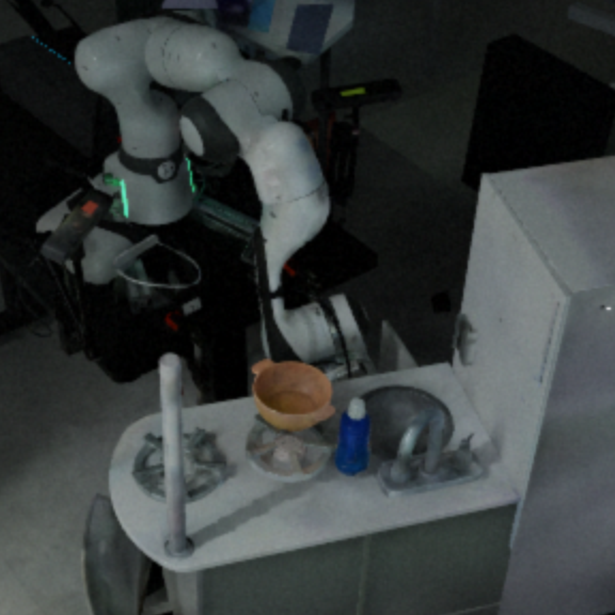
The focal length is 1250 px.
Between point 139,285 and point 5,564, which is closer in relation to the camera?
point 139,285

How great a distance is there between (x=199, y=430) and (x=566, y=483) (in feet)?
1.82

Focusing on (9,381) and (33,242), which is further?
(9,381)

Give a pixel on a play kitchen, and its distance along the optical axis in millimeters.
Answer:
(564, 263), 1643 millimeters

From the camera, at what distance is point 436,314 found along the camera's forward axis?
138.05 inches

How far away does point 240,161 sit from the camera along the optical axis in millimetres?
2720

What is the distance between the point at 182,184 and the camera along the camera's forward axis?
242.8 centimetres

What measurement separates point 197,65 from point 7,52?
98.3 cm

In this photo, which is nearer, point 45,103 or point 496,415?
point 496,415

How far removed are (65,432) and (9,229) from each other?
0.79 meters

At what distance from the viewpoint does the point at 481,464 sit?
1.88 meters

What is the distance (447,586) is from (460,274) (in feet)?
5.93

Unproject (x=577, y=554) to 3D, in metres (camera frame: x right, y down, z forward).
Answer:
(0.433, 0.395, 1.989)

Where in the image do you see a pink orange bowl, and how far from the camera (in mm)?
(293, 406), 1908 mm

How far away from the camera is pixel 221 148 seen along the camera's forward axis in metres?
1.98

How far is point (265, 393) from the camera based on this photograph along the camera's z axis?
1918 mm

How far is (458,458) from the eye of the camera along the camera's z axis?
6.024ft

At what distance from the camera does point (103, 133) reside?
104.51 inches

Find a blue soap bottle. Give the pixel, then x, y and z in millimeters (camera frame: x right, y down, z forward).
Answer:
(349,445), at (60, 198, 1794)

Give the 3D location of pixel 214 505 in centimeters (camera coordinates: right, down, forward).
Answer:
(-13.4, 28.5, 179.8)
